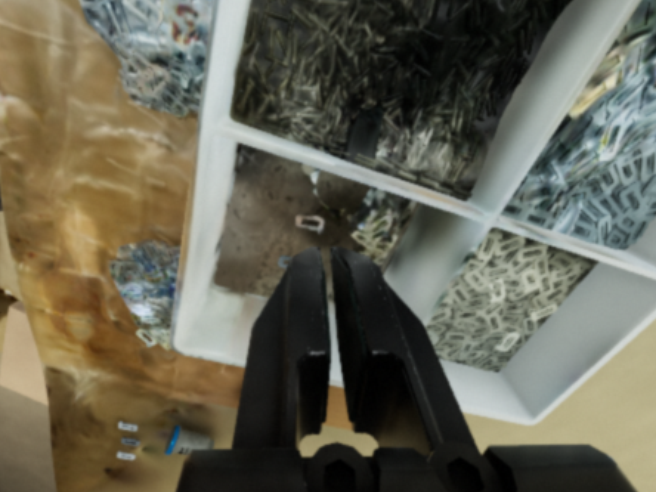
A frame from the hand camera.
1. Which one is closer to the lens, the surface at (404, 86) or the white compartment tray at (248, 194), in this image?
The surface at (404, 86).
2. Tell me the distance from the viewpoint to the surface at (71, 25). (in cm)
9.9cm.
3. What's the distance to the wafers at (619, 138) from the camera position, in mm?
99mm.
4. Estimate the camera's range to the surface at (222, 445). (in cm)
19.7cm.
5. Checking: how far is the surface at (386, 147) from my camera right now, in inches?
3.8in.
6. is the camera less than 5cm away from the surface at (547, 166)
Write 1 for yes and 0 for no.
0
